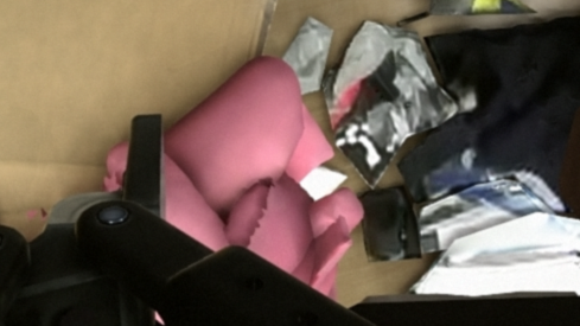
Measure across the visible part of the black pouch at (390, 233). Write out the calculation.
True size ≈ 8.3 cm
Edges: (384, 188), (394, 260)
Size in pixels = √((394 − 384)² + (260 − 188)²) = 73 px
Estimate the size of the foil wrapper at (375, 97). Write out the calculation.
True size ≈ 12.6 cm
Edges: (334, 136), (425, 52)
Size in pixels = √((425 − 334)² + (136 − 52)²) = 124 px
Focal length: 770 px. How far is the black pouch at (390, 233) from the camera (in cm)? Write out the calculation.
Depth = focal length × true size ÷ size in pixels = 770 × 8.3 ÷ 73 = 87.5 cm
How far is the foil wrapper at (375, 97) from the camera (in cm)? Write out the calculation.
Depth = focal length × true size ÷ size in pixels = 770 × 12.6 ÷ 124 = 78.2 cm
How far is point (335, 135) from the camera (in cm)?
80.4
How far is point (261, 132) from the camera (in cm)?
42.4
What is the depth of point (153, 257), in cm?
10.6
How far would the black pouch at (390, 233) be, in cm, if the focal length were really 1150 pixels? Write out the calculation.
Depth = focal length × true size ÷ size in pixels = 1150 × 8.3 ÷ 73 = 130.8 cm
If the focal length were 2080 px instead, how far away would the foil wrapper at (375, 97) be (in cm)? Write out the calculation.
Depth = focal length × true size ÷ size in pixels = 2080 × 12.6 ÷ 124 = 211.4 cm
